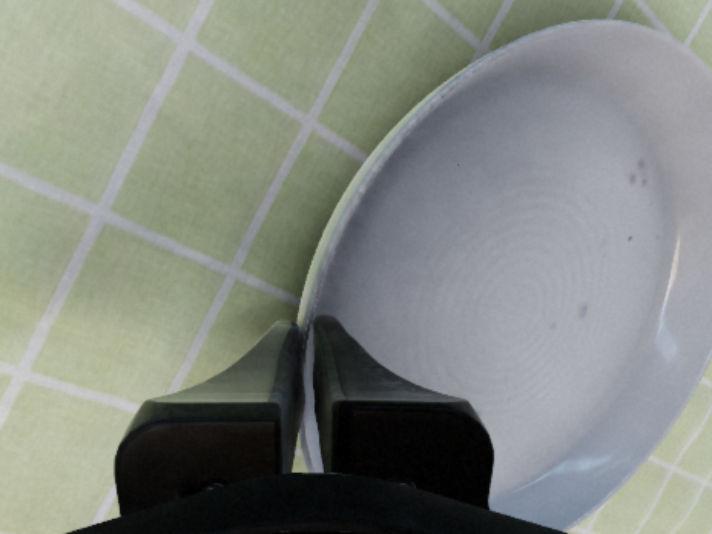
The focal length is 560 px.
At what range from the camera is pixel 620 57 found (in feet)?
0.591

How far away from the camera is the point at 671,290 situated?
0.243m

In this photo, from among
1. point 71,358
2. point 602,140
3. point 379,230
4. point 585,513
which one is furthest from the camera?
point 585,513

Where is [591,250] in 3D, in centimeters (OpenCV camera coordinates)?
(8.5, -0.6, 21.4)

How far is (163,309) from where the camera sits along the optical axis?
152 millimetres

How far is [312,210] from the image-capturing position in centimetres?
16.7

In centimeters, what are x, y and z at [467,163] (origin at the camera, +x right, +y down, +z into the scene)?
(3.3, -3.1, 17.5)

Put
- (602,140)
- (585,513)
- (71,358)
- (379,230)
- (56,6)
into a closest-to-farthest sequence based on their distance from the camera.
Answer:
(56,6), (71,358), (379,230), (602,140), (585,513)

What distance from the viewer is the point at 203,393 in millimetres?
90

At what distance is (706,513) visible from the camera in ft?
1.141

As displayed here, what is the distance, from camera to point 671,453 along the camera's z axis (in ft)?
1.013

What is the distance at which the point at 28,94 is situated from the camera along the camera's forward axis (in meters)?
0.123

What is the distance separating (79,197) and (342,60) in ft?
0.262

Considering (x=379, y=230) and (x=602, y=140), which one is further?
(x=602, y=140)

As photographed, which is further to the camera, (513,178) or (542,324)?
(542,324)

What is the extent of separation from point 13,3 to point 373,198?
0.325 ft

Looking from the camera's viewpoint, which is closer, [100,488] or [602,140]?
[100,488]

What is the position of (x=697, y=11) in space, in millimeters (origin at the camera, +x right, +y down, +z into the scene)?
(123, -93, 219)

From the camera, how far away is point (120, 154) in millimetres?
136

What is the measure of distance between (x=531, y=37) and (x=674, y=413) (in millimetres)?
172

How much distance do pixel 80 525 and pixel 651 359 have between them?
0.226 m

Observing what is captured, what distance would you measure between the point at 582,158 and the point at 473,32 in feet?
0.189

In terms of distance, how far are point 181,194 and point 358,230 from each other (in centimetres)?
5.0
